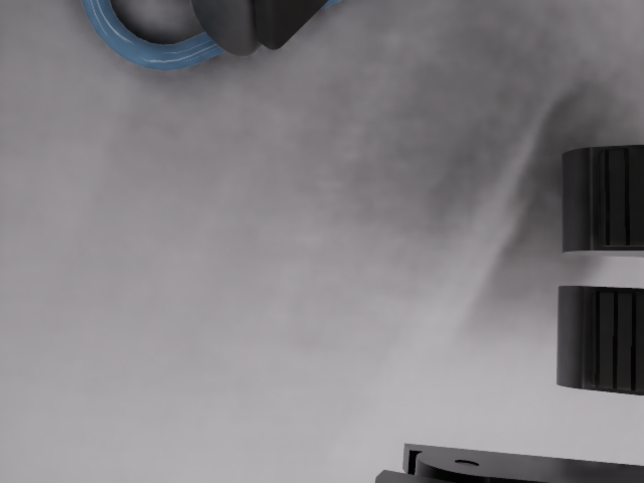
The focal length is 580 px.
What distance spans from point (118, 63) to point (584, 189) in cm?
9.9

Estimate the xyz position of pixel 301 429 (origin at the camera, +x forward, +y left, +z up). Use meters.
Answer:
(0.154, 0.005, -0.050)

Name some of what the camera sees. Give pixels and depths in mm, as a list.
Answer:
- blue hanger (147,50): 103 mm

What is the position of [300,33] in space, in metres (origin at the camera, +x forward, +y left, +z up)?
(0.115, 0.004, 0.041)

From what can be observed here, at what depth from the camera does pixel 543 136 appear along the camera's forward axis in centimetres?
14.0

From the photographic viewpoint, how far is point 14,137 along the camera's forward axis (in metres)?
0.108

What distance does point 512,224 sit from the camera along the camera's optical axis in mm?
148

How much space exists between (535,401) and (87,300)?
130 millimetres

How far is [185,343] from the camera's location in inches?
5.31

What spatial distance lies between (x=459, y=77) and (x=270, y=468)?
110 millimetres

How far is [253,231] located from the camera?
0.422 ft

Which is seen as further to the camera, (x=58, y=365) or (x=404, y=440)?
(x=404, y=440)

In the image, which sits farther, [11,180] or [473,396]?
[473,396]

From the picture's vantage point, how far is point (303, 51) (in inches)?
4.58

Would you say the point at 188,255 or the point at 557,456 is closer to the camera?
the point at 188,255

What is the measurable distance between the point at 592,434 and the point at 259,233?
0.134m

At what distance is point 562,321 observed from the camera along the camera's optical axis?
0.133m

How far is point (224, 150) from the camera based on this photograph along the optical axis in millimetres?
120
